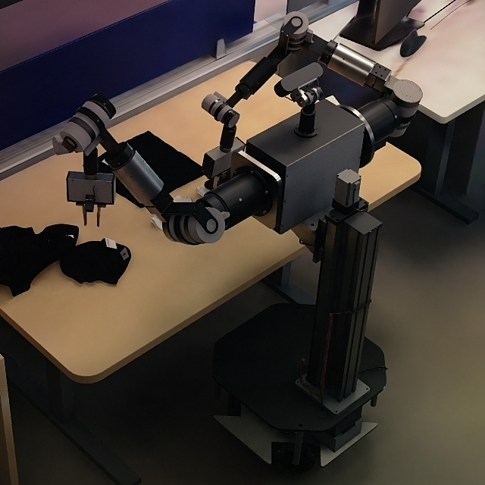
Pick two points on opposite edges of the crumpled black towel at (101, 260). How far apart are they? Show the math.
Physical size ≈ 20.9 cm
Opposite edges: (60, 259), (128, 262)
Apparent size = √((128 − 60)² + (262 − 259)²) = 68 px
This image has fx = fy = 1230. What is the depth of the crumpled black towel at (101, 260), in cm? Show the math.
Distance = focal length × physical size / apparent size = 1230 × 20.9 / 68 = 378.0 cm
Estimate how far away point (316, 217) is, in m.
3.645
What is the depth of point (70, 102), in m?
4.185
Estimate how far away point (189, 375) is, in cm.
447.2
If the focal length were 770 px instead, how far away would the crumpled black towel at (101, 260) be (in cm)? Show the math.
Distance = focal length × physical size / apparent size = 770 × 20.9 / 68 = 236.7 cm
